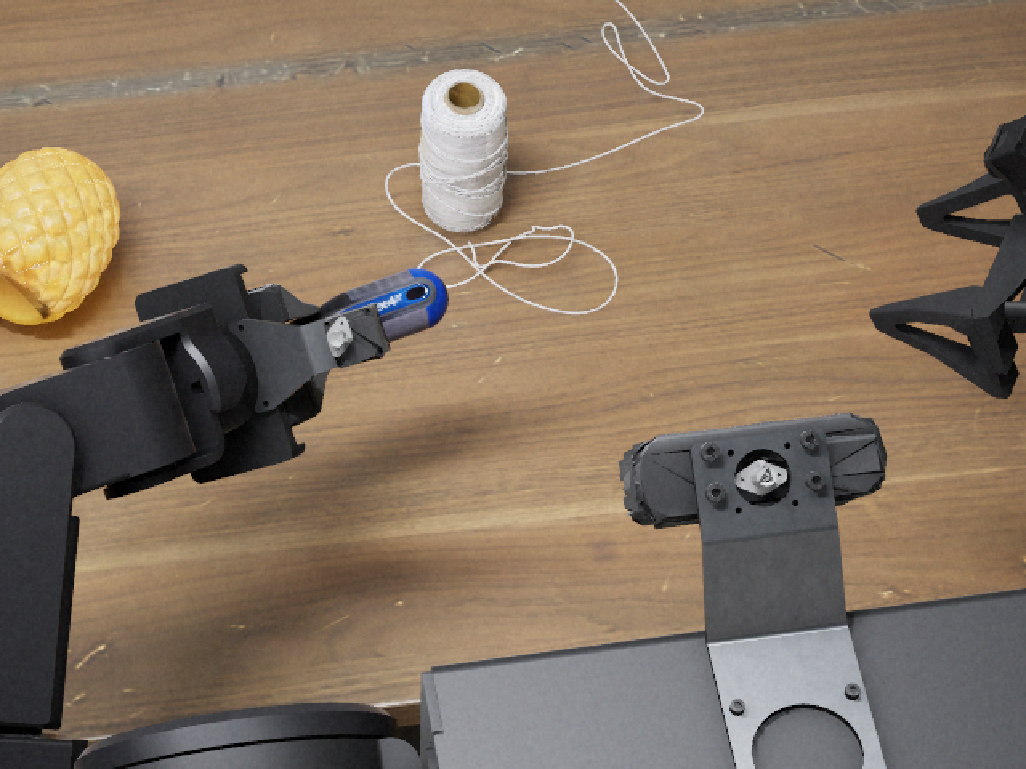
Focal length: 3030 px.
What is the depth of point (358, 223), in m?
1.864
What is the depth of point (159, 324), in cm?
146.4
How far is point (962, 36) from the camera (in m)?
1.967
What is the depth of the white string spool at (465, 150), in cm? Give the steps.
True size ≈ 5.3 cm
Edge pixels: (418, 150), (506, 150)
Apparent size = 506 - 418 = 88 px
Depth = focal length * true size / apparent size = 3030 * 5.3 / 88 = 182.5 cm
